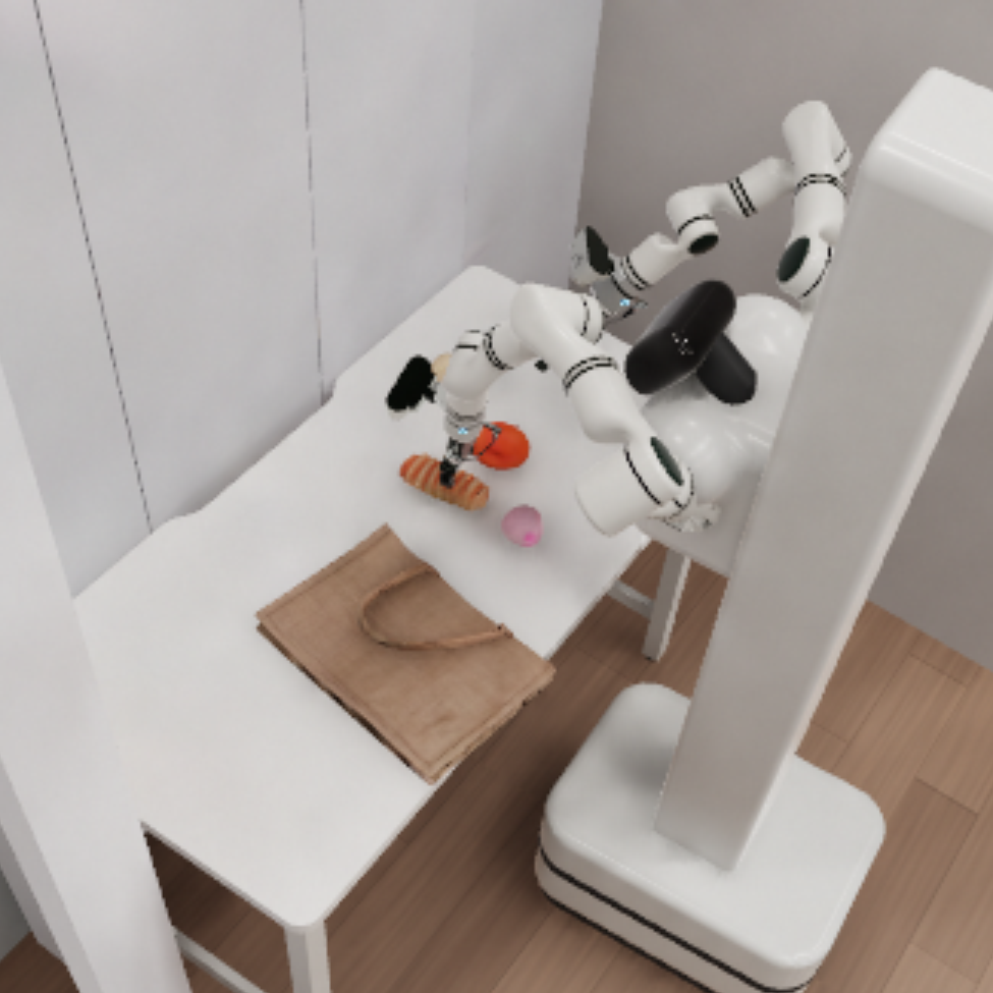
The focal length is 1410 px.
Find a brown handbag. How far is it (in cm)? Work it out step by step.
Pixel: (420, 685)
Edge pixels: (345, 711), (455, 590)
Apparent span = √((455 − 345)² + (711 − 590)²) = 164 px
Real span ≈ 25.4 cm
Distance = focal length × real span / apparent span = 1410 × 25.4 / 164 = 218.4 cm
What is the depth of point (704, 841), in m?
2.387
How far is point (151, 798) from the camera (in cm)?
189.3
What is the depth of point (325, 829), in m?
1.902
